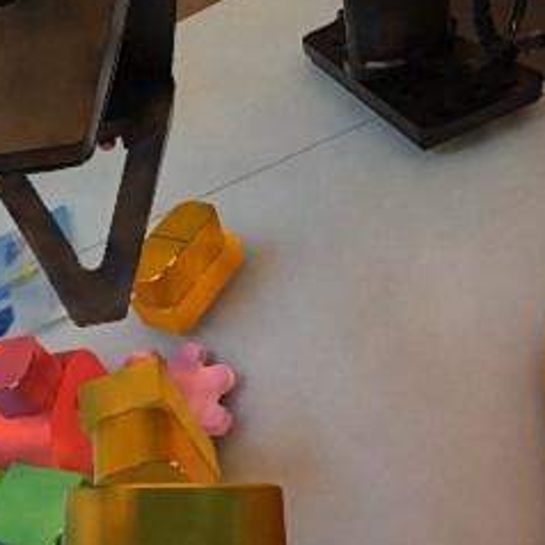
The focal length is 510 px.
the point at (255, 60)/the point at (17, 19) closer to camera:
point at (17, 19)
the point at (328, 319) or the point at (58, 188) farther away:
point at (58, 188)
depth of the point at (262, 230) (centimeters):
31.5
